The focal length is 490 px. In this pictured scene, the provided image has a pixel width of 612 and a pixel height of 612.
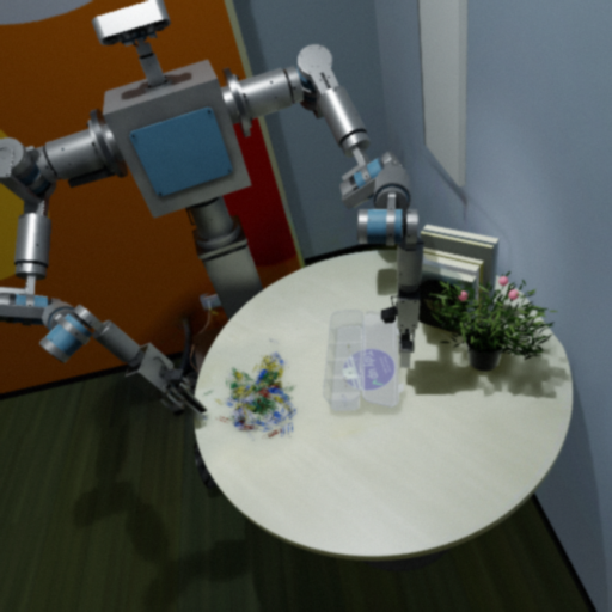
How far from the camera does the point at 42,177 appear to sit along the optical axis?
3.901 feet

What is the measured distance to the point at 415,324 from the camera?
969 mm

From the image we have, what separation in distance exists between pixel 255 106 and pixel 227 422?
774 mm

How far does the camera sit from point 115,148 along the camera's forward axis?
117.9 cm

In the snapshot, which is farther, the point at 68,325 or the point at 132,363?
the point at 132,363

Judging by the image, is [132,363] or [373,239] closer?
[373,239]

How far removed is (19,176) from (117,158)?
222 millimetres

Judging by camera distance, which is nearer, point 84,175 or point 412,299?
point 412,299

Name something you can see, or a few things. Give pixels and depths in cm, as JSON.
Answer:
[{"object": "clear organizer box", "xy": [373, 353], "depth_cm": 118.0}, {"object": "book", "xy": [457, 248], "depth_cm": 110.7}]

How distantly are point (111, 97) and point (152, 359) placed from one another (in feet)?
2.097

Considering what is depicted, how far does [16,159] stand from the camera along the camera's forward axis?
3.655ft

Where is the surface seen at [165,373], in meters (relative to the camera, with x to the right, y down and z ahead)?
(-0.308, 0.148, 1.072)

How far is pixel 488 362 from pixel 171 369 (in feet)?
2.307

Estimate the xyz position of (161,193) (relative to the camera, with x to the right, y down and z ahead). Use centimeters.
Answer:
(-36.3, -28.5, 123.0)

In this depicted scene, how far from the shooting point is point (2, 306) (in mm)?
1095

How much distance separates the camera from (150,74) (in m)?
1.125

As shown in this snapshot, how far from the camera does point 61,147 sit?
1157mm

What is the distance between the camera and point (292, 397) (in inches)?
46.32
